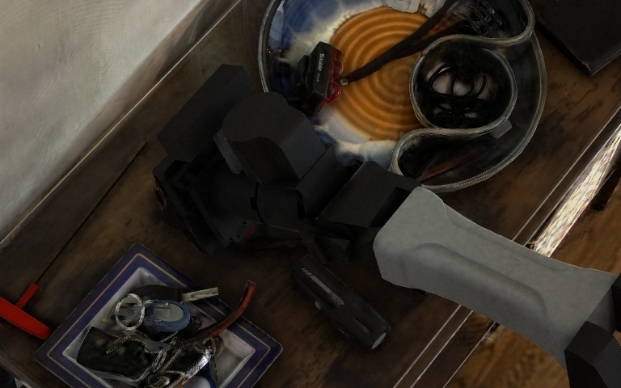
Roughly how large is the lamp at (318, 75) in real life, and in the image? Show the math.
Actual size ~ 6.8 cm
Edges: (313, 112), (323, 42)
Apparent size = sqrt((323 - 313)**2 + (112 - 42)**2) = 71 px
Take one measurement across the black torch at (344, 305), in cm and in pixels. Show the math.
Actual size ~ 10.4 cm
Edges: (299, 260), (381, 342)
Apparent size = sqrt((381 - 299)**2 + (342 - 260)**2) = 116 px
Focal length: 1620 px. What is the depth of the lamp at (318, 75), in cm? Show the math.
Distance from the camera = focal length * actual size / apparent size = 1620 * 6.8 / 71 = 155.2 cm
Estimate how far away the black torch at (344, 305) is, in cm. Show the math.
Distance from the camera = focal length * actual size / apparent size = 1620 * 10.4 / 116 = 145.2 cm
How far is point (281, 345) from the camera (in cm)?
141.6
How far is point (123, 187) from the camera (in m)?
1.501
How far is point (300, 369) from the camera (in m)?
1.433
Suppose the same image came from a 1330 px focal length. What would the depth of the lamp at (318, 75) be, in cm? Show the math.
Distance from the camera = focal length * actual size / apparent size = 1330 * 6.8 / 71 = 127.4 cm
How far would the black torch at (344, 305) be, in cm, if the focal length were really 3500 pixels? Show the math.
Distance from the camera = focal length * actual size / apparent size = 3500 * 10.4 / 116 = 313.8 cm
